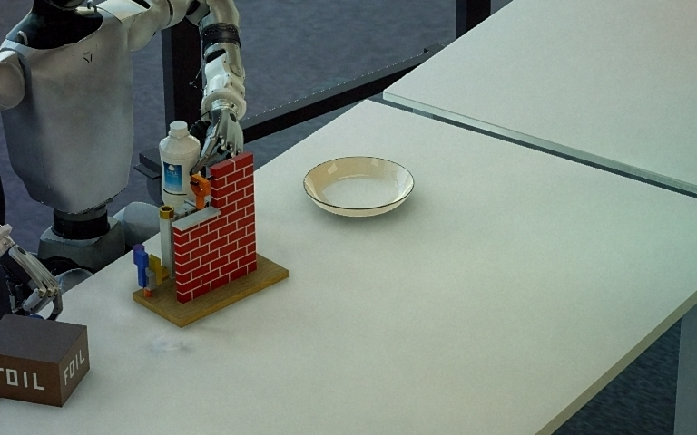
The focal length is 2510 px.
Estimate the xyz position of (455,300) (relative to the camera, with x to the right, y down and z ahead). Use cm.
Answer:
(16.4, 12.8, 385.4)

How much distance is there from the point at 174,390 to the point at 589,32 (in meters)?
1.426

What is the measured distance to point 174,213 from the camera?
382.1 cm

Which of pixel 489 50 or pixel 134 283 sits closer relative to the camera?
pixel 134 283

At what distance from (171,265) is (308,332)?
24.2 centimetres

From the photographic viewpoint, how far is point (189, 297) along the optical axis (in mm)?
3829

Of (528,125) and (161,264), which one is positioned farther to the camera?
(528,125)

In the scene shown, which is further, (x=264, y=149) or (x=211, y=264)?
(x=264, y=149)

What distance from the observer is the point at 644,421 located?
4.898m

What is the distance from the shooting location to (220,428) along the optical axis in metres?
3.552

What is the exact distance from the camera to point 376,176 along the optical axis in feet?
13.730

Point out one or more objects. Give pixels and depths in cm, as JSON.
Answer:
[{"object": "box", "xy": [55, 366], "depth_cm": 356.6}, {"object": "wall", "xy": [226, 227], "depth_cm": 383.1}, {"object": "dish", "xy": [368, 197], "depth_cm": 412.8}]

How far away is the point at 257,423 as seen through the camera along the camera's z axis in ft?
11.685

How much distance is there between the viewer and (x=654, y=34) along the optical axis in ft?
15.451

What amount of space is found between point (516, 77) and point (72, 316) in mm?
1110

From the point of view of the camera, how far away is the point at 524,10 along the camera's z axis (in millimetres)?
4811

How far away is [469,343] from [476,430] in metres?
0.232

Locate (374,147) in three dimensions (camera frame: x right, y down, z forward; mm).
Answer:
(44, -121, 4303)
